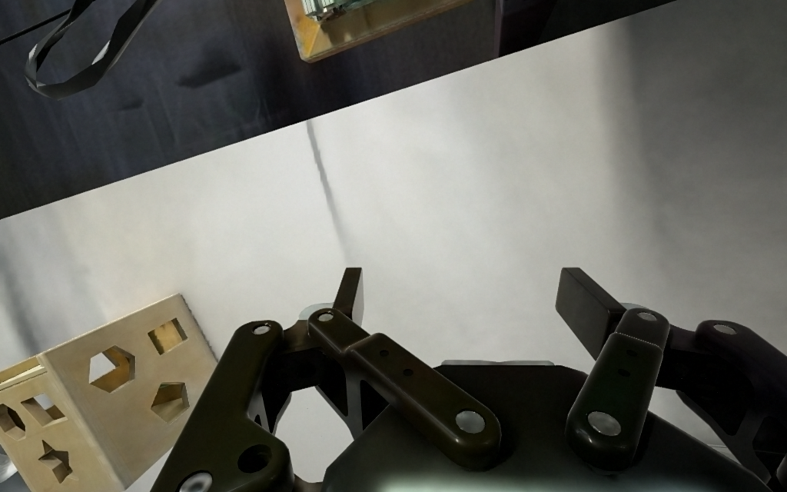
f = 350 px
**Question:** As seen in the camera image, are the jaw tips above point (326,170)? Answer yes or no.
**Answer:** No

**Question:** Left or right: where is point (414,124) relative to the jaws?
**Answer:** left

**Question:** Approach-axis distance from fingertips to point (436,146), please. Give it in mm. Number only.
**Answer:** 165

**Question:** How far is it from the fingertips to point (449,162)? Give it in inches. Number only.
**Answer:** 6.4

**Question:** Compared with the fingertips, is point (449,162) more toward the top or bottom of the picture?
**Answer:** Top

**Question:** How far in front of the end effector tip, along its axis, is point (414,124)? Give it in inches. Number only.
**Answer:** 6.8

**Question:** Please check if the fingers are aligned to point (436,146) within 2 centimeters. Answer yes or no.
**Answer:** No

